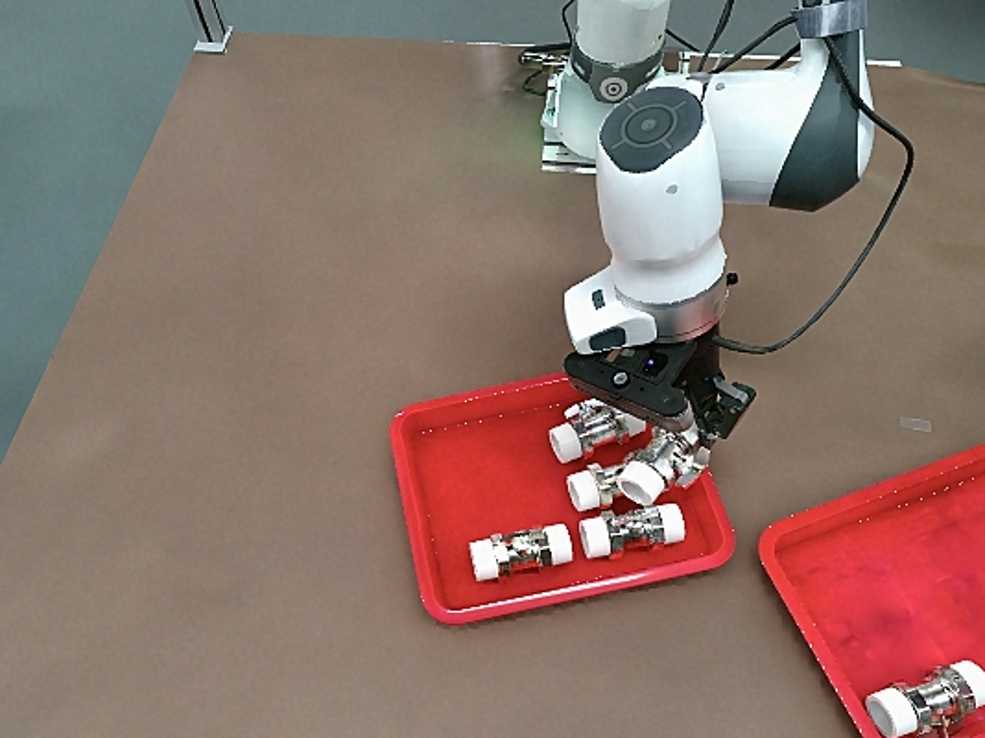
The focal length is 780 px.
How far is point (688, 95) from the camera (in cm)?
52.8
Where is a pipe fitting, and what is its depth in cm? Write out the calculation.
Pixel: (664, 451)
Endpoints: (617, 483), (698, 442)
Apparent size = √((698 − 617)² + (483 − 442)²) = 91 px
Actual size ≈ 8.8 cm
Depth = focal length × actual size / apparent size = 780 × 8.8 / 91 = 75.4 cm
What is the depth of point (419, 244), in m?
1.074
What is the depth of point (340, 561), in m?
0.866
